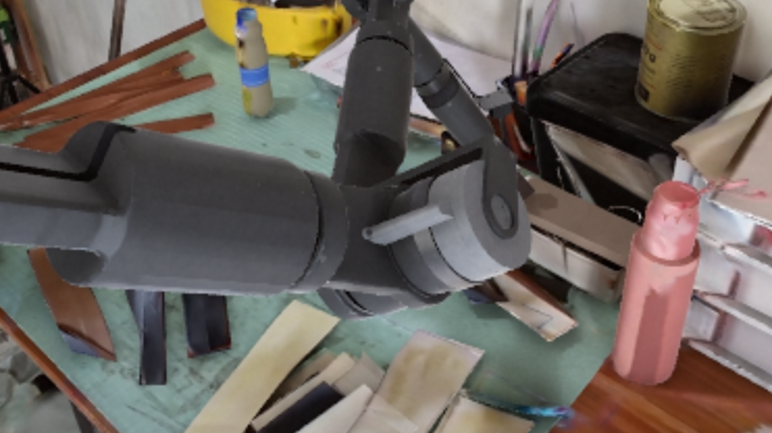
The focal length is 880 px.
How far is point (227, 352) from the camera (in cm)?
98.5
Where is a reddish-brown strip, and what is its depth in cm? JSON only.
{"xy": [196, 80], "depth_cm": 145.6}
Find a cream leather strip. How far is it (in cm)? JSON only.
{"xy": [292, 332], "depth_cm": 99.9}
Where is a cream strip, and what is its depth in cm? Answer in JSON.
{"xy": [427, 390], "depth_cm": 91.7}
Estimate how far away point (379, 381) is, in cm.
92.4
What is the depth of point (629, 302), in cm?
89.4
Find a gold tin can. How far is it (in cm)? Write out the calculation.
Pixel: (698, 84)
Endpoints: (643, 46), (734, 60)
Size in pixels = sqrt((734 - 643)**2 + (60 - 46)**2) = 92 px
True size ~ 10.2 cm
Depth = focal length * true size / size in pixels = 880 * 10.2 / 92 = 97.6 cm
